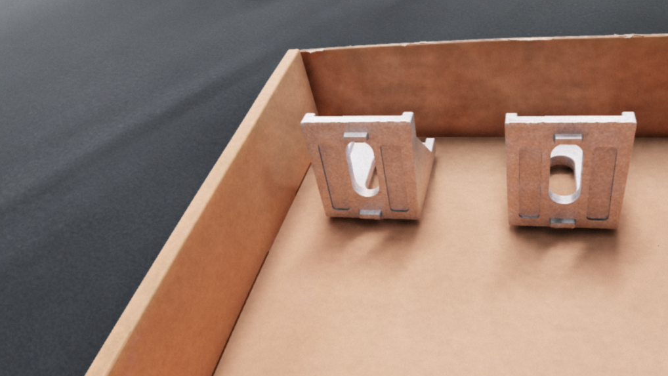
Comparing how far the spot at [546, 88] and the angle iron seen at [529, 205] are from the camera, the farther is the spot at [546, 88].
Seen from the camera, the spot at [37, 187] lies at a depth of 11in.
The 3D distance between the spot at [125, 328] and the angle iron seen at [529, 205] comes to 5in.
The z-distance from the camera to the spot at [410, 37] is 13in.
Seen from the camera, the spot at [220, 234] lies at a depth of 7in.
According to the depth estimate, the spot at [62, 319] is 8in from the camera.
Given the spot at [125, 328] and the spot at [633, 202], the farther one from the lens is the spot at [633, 202].
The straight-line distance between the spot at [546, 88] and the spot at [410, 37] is 4in.
